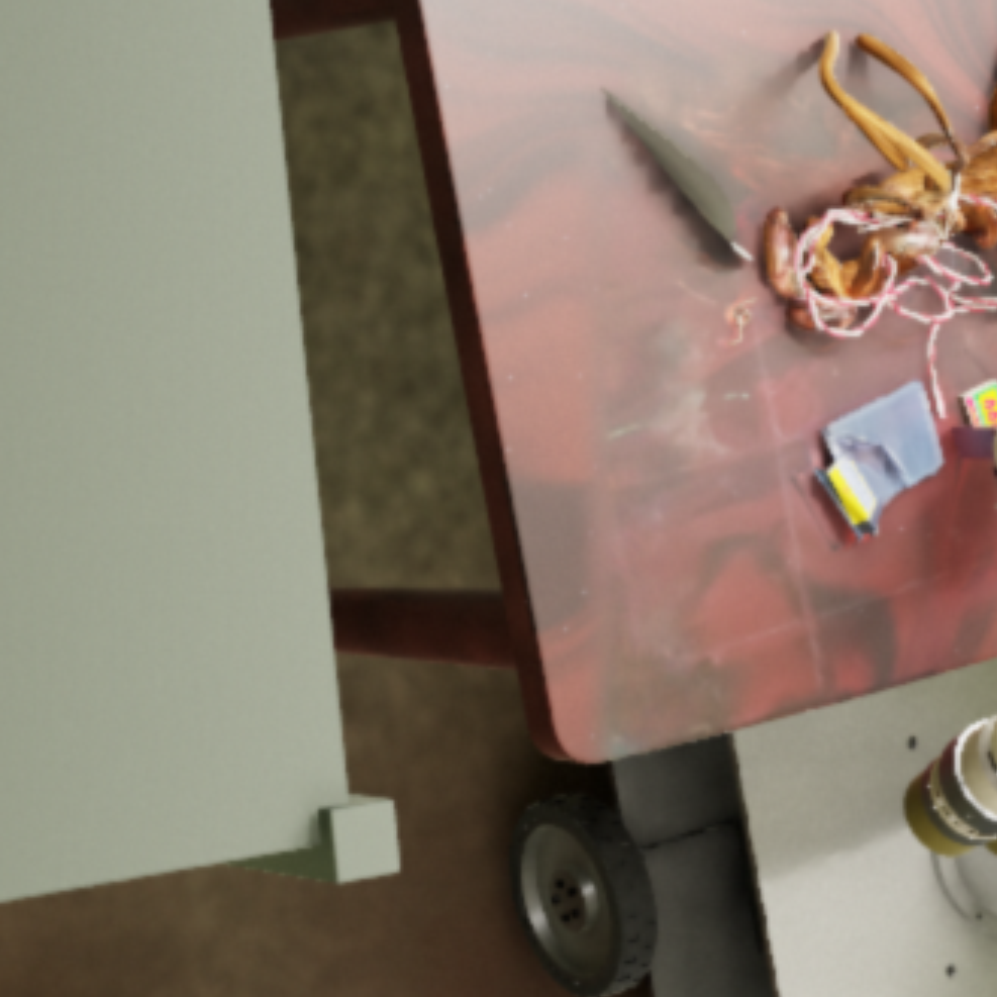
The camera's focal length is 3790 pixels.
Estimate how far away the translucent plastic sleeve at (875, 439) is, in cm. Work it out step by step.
Actual size ≈ 7.8 cm
Edges: (855, 409), (907, 487)
Apparent size = √((907 − 855)² + (487 − 409)²) = 94 px
Distance = focal length × actual size ÷ apparent size = 3790 × 7.8 ÷ 94 = 314.5 cm
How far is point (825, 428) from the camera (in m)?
2.966
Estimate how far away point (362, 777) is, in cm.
356.6
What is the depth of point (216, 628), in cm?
148.3
